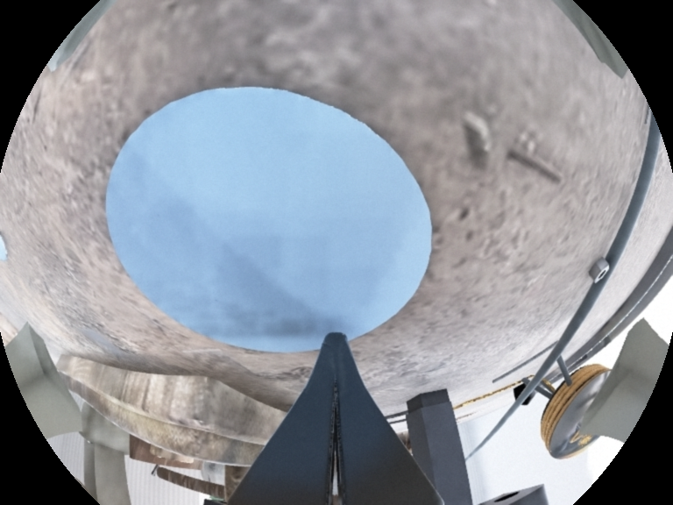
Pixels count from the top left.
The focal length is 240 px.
- depth to the spot at (442,355): 15.0 cm.
- depth at the light blue round metal disc seen at (298,181): 5.5 cm.
- more distant: the spot at (436,390) or the spot at (485,306): The spot at (436,390).
- dist the spot at (111,284) to the light blue round metal disc seen at (298,181): 10.7 cm.
- the spot at (111,284) depth: 7.8 cm.
- 3D distance between the spot at (381,245) and the spot at (485,306): 8.3 cm.
- distance camera to the spot at (478,46): 3.3 cm.
- the spot at (381,245) camera distance: 7.0 cm.
